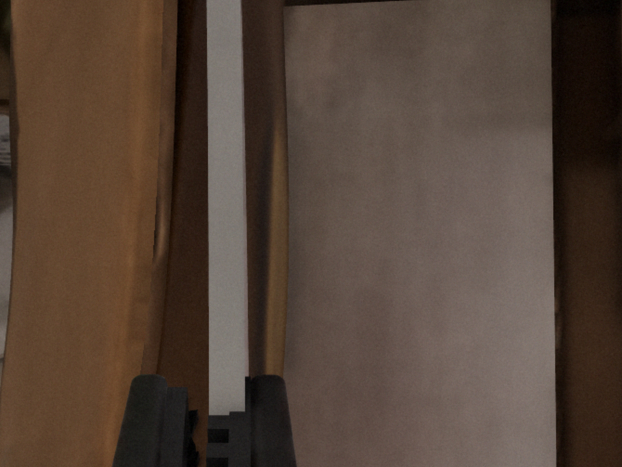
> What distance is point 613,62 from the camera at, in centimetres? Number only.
44.0
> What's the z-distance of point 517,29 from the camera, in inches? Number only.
17.2
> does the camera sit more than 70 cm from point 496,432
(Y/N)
N
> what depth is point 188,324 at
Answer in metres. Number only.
0.292
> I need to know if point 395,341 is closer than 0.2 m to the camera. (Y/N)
N
